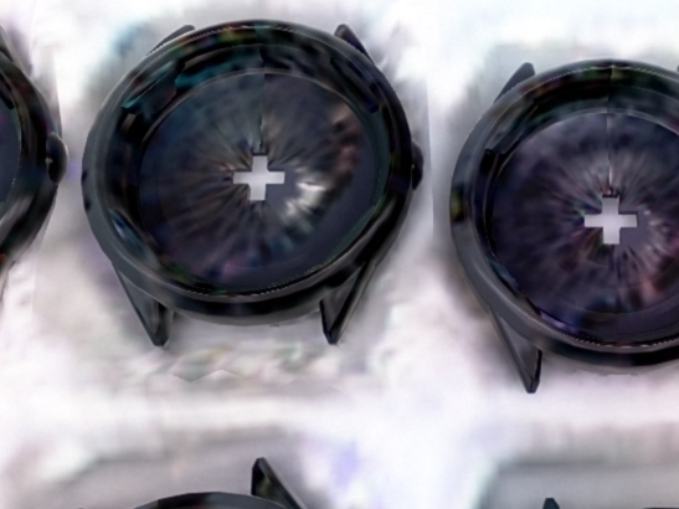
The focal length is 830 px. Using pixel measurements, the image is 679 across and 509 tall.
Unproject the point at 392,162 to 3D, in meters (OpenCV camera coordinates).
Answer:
(0.008, -0.013, 0.117)

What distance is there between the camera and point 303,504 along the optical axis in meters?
0.109

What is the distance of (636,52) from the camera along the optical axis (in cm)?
12.7

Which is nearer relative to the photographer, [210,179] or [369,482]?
[369,482]

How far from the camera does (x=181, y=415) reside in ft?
0.372

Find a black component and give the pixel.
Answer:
(186, 219)

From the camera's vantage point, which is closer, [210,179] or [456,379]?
[456,379]

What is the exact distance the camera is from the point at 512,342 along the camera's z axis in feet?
0.351

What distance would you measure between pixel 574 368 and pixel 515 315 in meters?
0.011

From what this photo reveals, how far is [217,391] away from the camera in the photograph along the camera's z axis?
0.112 m

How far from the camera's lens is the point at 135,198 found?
0.423 ft

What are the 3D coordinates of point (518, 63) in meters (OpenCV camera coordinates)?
(0.028, -0.030, 0.131)

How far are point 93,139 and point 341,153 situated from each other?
3.4 centimetres

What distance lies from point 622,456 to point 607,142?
0.046 m

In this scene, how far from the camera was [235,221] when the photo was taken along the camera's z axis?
0.126 metres

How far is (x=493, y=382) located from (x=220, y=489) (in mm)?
39

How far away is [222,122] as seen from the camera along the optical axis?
13.2cm
